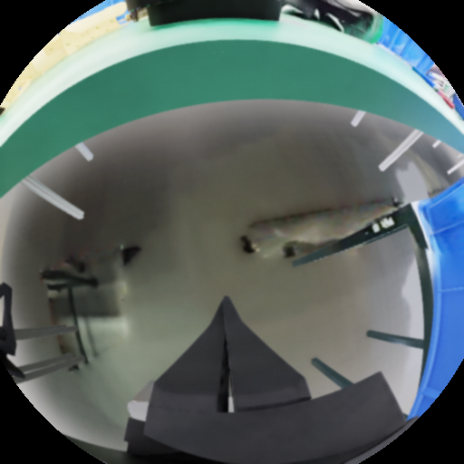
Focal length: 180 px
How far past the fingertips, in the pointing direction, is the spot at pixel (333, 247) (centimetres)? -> 29.1
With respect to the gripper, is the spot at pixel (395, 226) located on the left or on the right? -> right
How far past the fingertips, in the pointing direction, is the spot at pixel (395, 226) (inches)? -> 4.4
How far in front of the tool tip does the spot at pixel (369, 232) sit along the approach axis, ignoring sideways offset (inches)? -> 6.9
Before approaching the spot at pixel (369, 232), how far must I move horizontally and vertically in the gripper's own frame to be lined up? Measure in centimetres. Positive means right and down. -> 28.7, 2.8
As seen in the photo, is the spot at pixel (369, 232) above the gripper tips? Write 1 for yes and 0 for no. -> 1
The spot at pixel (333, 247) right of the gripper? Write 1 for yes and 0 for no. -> 1
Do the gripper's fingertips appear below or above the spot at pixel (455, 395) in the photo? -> above
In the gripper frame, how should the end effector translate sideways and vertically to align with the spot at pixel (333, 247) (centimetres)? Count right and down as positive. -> 28.9, 12.1
